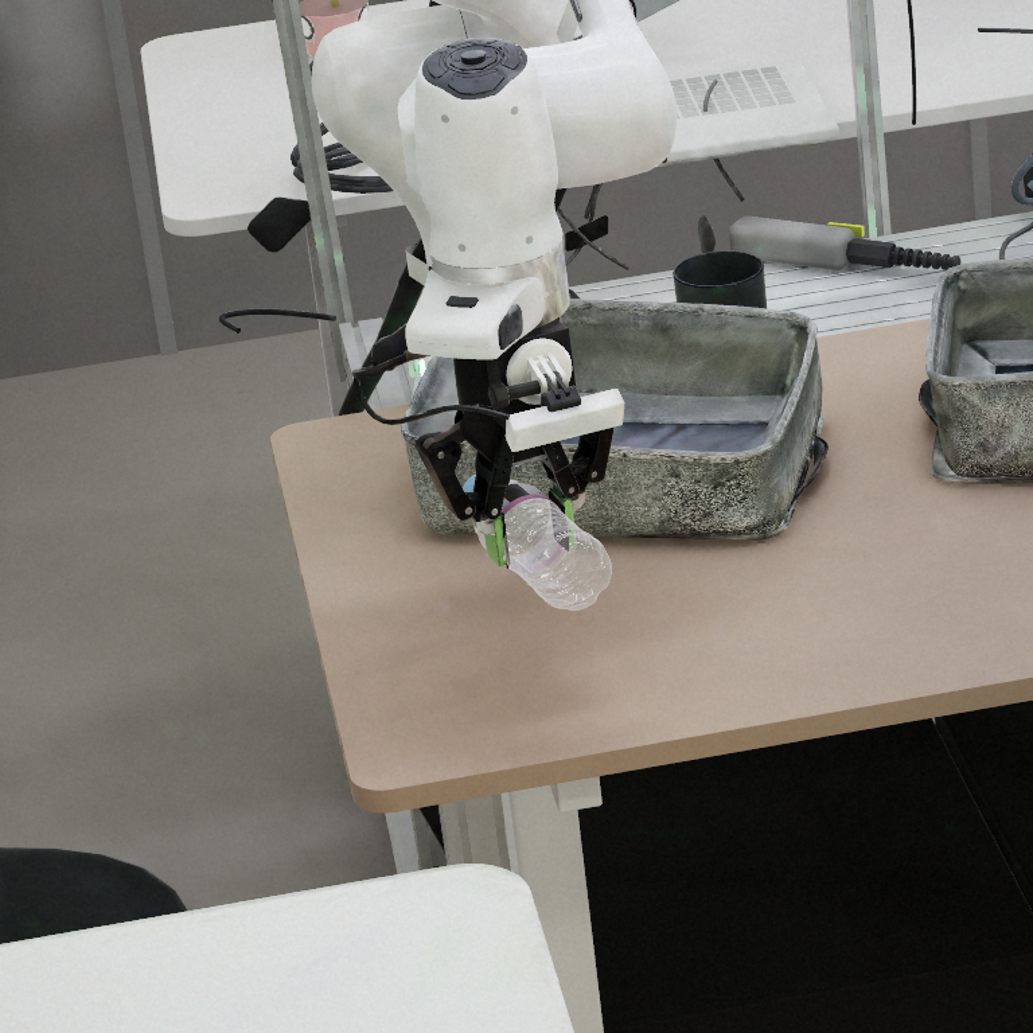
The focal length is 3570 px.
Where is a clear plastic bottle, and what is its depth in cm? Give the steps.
Location: (541, 552)
Edge pixels: (521, 576), (570, 520)
Size in pixels = √((570 - 521)² + (576 - 520)²) = 74 px
Physical size ≈ 5.1 cm
Distance from the camera = focal length · physical size / size in pixels = 3570 · 5.1 / 74 = 246.0 cm
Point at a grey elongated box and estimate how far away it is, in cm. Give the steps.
Location: (763, 242)
Edge pixels: (843, 268), (846, 224)
Size in pixels = √((846 - 843)² + (268 - 224)²) = 44 px
Physical size ≈ 4.4 cm
Distance from the camera = focal length · physical size / size in pixels = 3570 · 4.4 / 44 = 357.0 cm
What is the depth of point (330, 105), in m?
2.906
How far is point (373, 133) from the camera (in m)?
2.908
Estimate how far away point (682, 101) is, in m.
3.504
